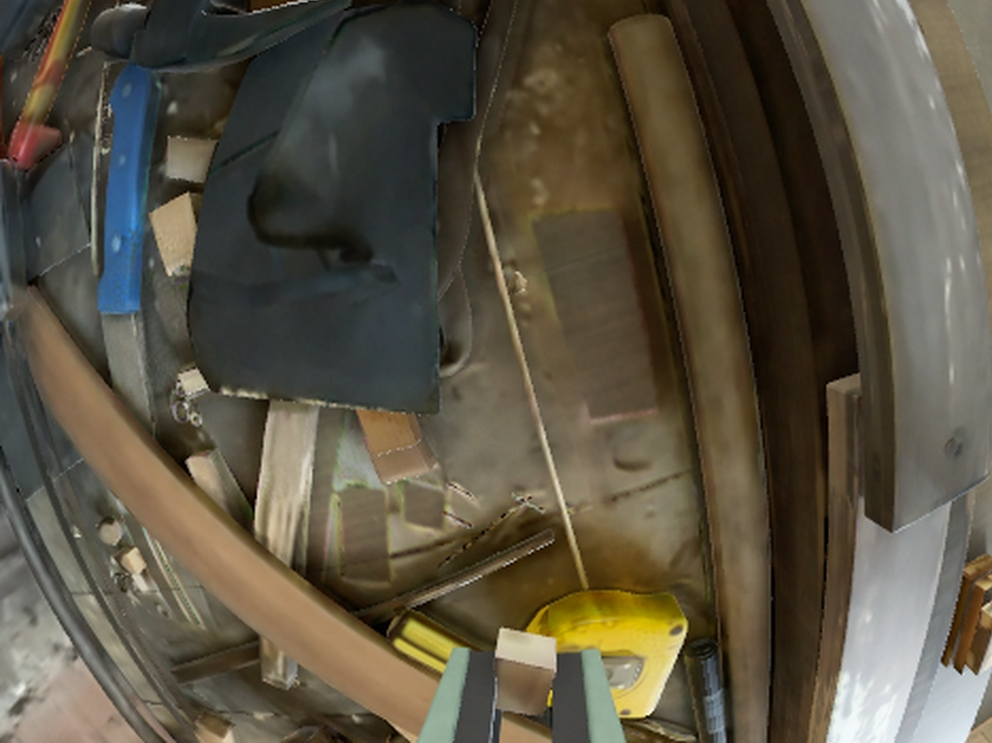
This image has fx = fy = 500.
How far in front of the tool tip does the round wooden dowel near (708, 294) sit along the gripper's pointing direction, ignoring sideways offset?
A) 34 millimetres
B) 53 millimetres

B) 53 millimetres

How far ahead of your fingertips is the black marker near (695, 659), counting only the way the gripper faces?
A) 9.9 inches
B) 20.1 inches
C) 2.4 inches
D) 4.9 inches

C) 2.4 inches

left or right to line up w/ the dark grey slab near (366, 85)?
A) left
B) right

A) left

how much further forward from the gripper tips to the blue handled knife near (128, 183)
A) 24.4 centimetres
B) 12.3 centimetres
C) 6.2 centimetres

C) 6.2 centimetres

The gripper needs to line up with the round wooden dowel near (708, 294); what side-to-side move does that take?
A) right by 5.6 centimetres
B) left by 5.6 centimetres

A) right by 5.6 centimetres

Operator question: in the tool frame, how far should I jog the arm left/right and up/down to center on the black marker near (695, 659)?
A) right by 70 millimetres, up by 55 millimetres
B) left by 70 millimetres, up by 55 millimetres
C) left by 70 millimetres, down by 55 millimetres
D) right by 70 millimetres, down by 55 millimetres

D) right by 70 millimetres, down by 55 millimetres

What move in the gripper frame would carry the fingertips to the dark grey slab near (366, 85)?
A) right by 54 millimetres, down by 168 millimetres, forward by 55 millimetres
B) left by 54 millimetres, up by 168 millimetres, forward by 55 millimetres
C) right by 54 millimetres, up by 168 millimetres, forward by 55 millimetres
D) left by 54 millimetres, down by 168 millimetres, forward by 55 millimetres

B) left by 54 millimetres, up by 168 millimetres, forward by 55 millimetres

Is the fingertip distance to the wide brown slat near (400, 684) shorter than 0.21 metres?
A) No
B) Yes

B) Yes

